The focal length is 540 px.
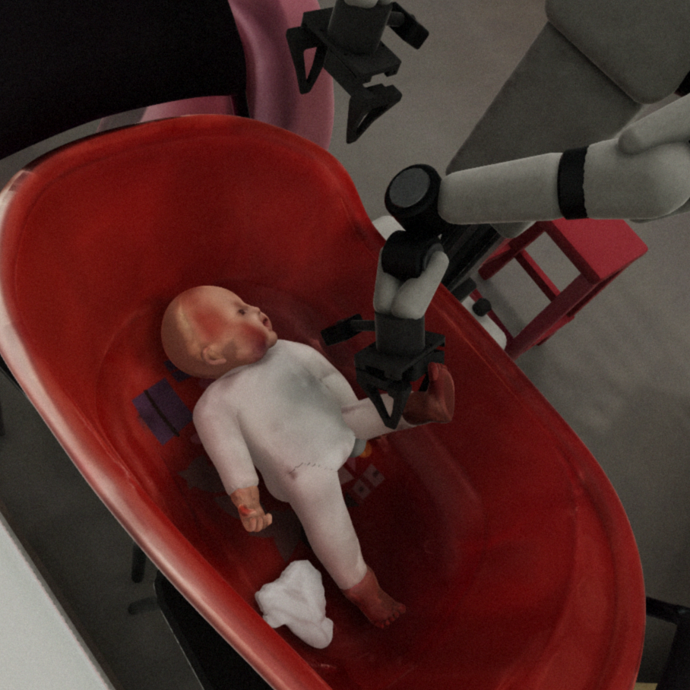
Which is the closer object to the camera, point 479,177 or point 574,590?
point 479,177

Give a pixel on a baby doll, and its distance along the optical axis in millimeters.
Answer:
(302, 426), 653 millimeters

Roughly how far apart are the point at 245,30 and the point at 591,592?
31.91 inches

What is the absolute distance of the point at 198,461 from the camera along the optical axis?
671mm

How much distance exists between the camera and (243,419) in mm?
646

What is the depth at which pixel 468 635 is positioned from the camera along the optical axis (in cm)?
60.7

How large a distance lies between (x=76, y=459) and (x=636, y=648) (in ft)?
1.870

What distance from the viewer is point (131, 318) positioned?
0.687m

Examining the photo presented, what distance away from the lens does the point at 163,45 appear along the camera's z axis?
64.5 cm

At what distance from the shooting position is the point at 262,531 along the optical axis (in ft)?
2.153

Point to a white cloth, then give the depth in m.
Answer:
(294, 601), 0.606 m

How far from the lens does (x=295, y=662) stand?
0.410 metres

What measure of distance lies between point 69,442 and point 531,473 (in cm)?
54.0

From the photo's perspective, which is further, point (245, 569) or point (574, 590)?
point (245, 569)

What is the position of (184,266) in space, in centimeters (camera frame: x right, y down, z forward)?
(-21.6, -10.5, 72.5)

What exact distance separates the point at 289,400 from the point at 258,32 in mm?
497

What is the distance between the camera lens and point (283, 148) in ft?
2.267

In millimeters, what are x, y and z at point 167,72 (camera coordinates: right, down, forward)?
(-217, -332, 663)
